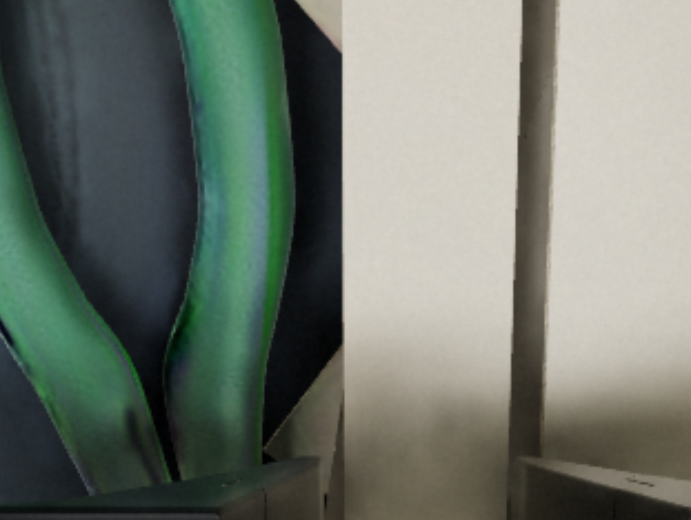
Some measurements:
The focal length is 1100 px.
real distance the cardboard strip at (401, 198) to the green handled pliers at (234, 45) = 1.4 inches.
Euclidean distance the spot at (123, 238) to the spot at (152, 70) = 1.2 inches.
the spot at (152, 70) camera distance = 7.2 inches.
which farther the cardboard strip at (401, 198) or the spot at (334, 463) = The spot at (334, 463).
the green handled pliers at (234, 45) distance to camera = 6.6 inches.
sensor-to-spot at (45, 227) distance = 7.2 inches.
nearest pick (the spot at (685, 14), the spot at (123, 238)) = The spot at (685, 14).
